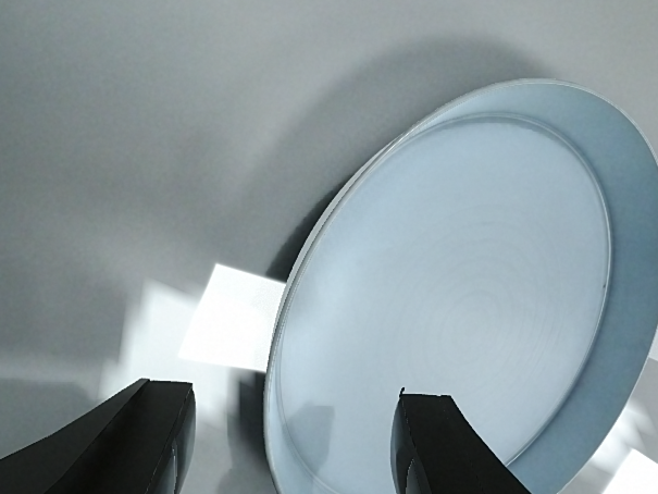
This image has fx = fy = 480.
### Measured only along the gripper's pointing direction, how far away from the fingertips is the spot at [620, 201]?
86 millimetres

### Robot: what's my move to the spot at [627, 149] in my own frame, on all axes?
right by 119 millimetres / up by 60 millimetres / forward by 71 millimetres

### What is the vertical displacement of the spot at [389, 288] from the gripper axis in the gripper's own frame?
up by 16 millimetres

### Relative to my fingertips, how far to the side is the spot at [620, 201]?
right by 129 millimetres

### State whether the spot at [389, 288] appears left or right of the gripper.
right

### What is the projected distance from the fingertips to the spot at [389, 288] along the approach direction?
48 millimetres

